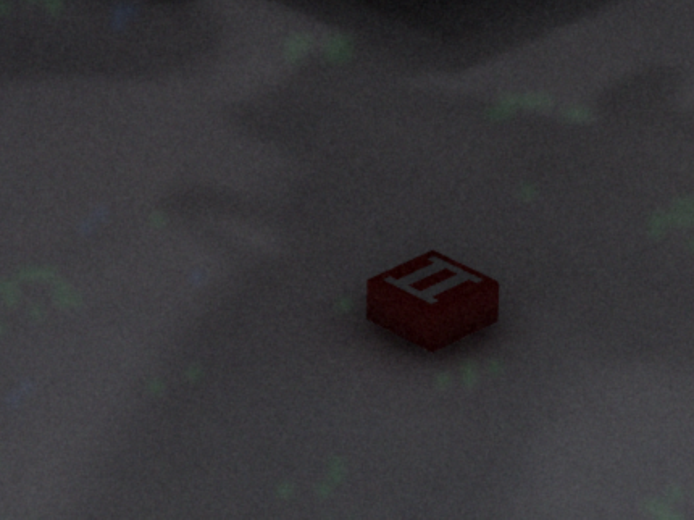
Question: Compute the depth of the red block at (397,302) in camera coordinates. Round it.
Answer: It's 62 cm away.

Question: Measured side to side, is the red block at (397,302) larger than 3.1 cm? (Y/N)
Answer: N

